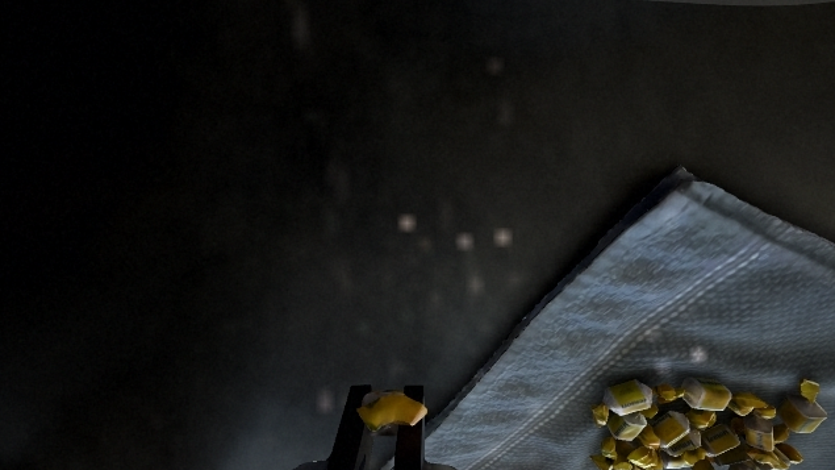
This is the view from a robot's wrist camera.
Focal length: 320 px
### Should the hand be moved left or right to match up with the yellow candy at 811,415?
right

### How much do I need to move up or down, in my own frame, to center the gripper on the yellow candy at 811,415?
down: 60 mm

